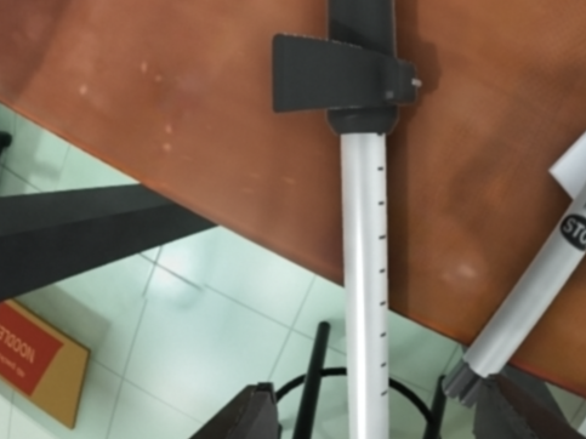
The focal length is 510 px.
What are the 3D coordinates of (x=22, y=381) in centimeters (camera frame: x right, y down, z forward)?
(-74.2, 42.8, 119.1)

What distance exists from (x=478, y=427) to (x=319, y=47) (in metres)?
0.102

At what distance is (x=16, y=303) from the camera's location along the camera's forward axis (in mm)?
1162

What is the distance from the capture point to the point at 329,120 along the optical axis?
0.507ft

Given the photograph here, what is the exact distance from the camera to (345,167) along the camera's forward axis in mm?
157

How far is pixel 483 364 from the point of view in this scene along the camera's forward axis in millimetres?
148

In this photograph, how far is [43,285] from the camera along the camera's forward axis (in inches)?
14.88

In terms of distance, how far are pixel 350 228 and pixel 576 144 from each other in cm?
8.2

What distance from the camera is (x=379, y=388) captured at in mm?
161

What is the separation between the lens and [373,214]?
0.507ft

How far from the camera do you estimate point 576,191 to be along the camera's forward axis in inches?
5.86

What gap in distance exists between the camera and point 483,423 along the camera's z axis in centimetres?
8.1

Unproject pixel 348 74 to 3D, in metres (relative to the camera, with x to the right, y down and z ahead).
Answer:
(0.015, -0.040, 0.136)

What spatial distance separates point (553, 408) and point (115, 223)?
451 mm

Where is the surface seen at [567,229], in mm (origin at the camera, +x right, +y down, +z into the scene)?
(84, 3, 140)

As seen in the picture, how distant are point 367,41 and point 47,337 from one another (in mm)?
1240
